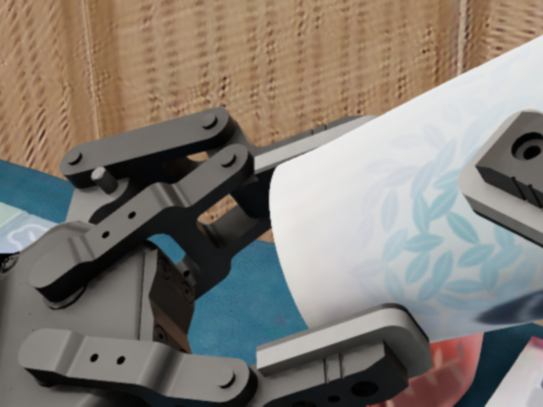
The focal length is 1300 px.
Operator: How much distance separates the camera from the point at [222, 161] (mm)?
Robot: 357 mm
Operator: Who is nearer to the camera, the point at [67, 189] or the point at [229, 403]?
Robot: The point at [229, 403]
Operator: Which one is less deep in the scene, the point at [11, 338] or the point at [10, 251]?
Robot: The point at [11, 338]
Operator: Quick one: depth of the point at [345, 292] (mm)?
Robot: 306 mm
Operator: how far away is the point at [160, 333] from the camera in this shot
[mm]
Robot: 338 mm
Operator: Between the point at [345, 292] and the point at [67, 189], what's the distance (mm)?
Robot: 645 mm
